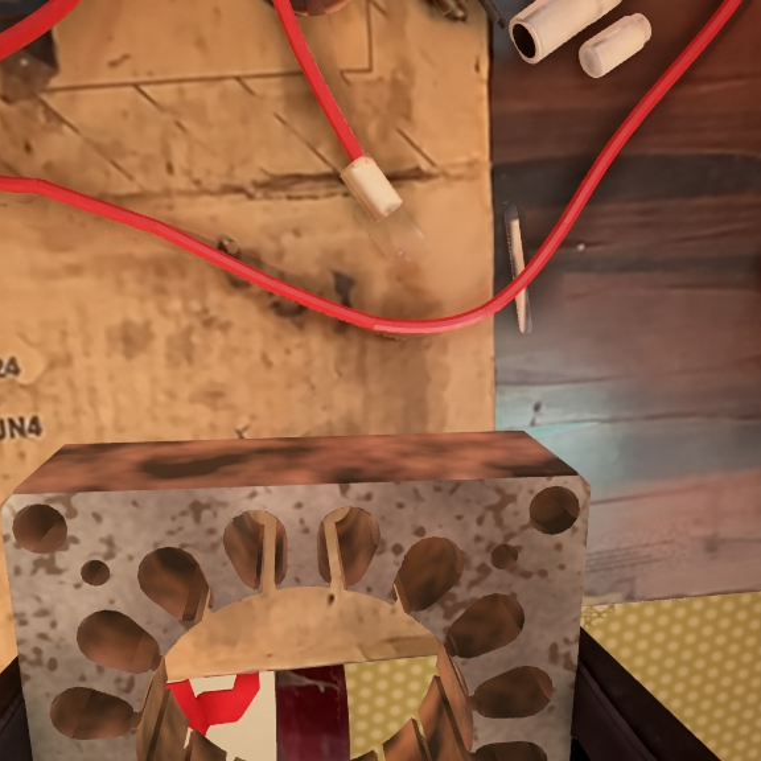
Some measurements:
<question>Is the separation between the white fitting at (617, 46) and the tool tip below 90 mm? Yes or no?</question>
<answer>no</answer>
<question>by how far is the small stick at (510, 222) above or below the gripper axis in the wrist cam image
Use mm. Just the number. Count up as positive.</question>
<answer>+28</answer>
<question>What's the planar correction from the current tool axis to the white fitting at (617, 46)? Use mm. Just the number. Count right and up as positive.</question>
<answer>(+96, +76)</answer>
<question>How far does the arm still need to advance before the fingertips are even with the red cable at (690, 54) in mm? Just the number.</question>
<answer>145</answer>
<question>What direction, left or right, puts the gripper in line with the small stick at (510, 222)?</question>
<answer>right</answer>
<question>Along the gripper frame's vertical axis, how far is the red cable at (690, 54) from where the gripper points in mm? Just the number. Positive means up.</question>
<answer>+73</answer>
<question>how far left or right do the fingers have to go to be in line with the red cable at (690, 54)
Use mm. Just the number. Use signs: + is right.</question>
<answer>+121</answer>
